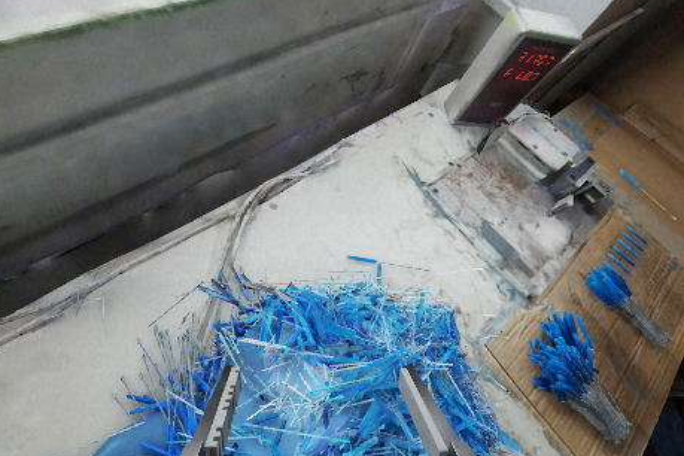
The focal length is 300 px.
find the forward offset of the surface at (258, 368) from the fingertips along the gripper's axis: 10.5cm
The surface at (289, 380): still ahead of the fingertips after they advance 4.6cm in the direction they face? yes
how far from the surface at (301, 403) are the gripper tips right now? 11.3cm
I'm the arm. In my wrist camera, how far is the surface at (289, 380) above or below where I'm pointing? 7.6cm down
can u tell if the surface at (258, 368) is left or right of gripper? left
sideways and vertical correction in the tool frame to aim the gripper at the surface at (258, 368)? 4.7cm left and 7.5cm down
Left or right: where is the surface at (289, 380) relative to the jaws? left
